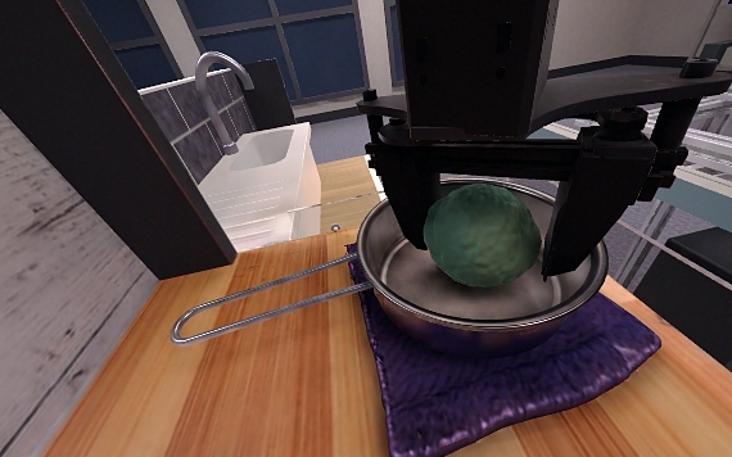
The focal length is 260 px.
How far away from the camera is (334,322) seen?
131 mm

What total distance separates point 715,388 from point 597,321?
35mm

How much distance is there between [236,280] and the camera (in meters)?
0.170

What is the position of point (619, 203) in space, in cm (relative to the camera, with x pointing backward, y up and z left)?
(-6.9, 0.7, -7.1)

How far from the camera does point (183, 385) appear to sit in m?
0.120

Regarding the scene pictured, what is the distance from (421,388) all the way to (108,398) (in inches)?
5.32

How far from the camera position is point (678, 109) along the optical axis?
6.0cm

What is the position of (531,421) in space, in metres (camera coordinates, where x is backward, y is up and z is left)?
(-0.084, -0.065, -0.056)

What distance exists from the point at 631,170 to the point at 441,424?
90mm

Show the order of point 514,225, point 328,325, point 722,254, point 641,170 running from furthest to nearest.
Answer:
point 722,254 → point 328,325 → point 514,225 → point 641,170

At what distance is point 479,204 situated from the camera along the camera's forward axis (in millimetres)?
95

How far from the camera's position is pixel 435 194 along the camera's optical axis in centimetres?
12.2

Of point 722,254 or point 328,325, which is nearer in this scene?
point 328,325

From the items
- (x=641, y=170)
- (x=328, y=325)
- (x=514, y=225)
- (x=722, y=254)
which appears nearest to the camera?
(x=641, y=170)

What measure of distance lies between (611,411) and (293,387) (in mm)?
114

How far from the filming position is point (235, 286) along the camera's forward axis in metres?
0.165

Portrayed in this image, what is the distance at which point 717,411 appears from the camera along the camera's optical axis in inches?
2.98

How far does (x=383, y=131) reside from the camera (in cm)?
10.0

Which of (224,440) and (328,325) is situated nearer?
(224,440)

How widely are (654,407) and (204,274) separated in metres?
0.226

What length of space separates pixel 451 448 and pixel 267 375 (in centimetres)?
7.8

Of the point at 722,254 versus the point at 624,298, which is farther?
the point at 722,254

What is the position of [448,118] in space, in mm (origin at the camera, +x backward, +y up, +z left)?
(-60, 25, -20)
